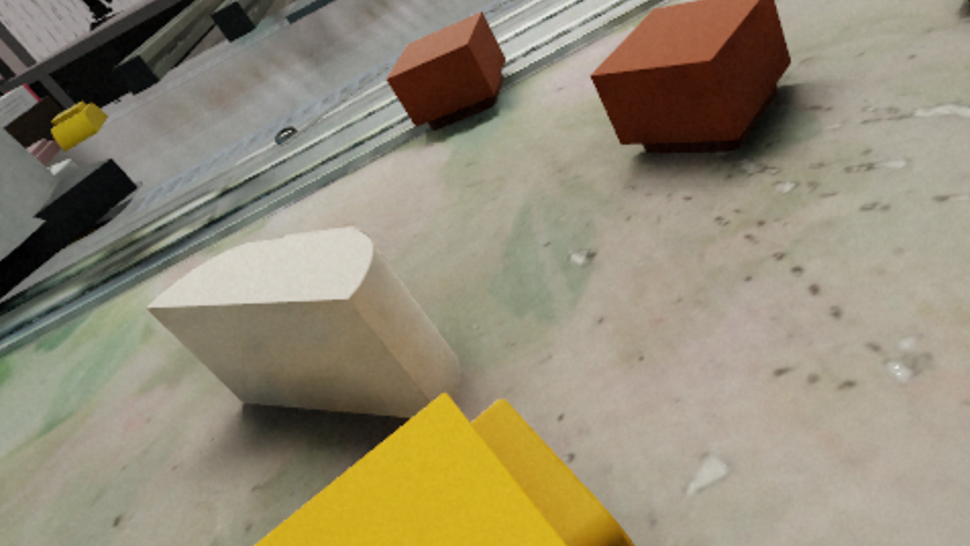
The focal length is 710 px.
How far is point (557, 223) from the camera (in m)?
0.166
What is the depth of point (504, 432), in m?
0.078
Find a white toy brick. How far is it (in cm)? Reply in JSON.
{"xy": [341, 312], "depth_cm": 11.6}
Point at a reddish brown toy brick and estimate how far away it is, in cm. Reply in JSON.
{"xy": [433, 72], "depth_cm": 23.5}
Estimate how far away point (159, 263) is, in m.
0.270
